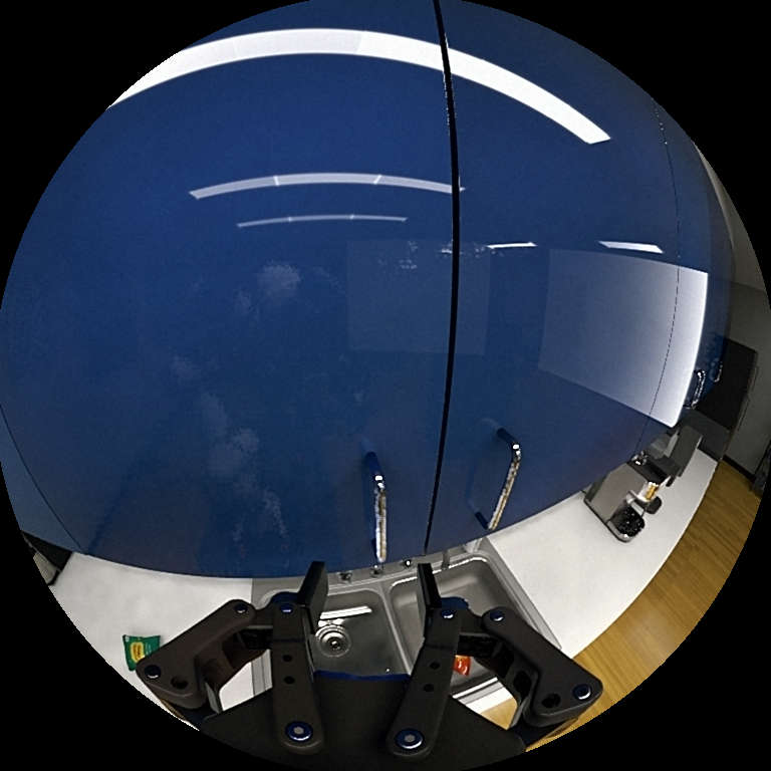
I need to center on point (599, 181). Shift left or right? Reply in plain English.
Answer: Right, no doubt.
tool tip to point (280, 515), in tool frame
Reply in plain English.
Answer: 7.4 centimeters to the left, 0.4 centimeters up and 6.1 centimeters forward, gripper frame.
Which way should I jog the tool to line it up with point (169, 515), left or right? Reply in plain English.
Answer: Left!
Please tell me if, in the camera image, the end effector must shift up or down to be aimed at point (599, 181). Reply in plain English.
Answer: Up from the camera's view.
